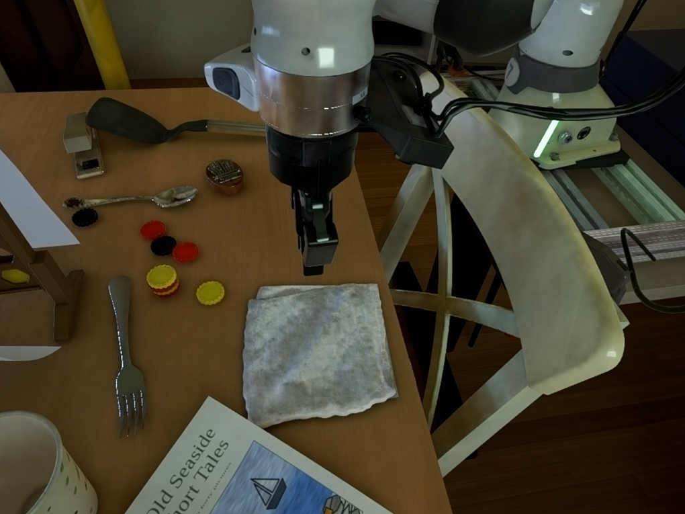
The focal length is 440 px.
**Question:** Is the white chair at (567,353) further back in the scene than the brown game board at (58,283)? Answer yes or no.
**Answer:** no

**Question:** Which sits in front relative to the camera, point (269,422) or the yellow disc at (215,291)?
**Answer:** point (269,422)

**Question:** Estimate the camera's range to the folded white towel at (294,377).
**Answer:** approx. 45.2 centimetres

